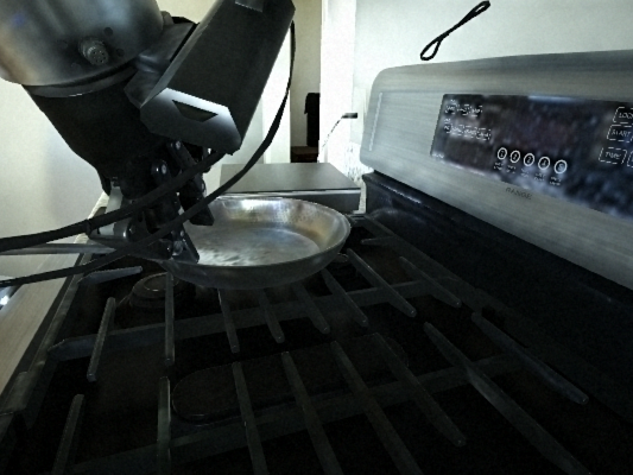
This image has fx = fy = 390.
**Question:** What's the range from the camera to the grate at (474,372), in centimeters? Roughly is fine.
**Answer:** ~33 cm

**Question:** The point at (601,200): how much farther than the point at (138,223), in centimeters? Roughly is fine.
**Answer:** ~6 cm

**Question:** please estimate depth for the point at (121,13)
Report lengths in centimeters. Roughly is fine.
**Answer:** ~18 cm

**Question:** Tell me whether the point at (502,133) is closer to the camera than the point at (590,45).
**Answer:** yes

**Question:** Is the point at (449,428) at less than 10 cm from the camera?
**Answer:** no

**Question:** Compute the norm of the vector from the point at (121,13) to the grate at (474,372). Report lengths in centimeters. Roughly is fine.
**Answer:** ~34 cm

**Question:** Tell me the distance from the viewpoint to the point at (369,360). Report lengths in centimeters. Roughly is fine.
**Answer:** ~38 cm

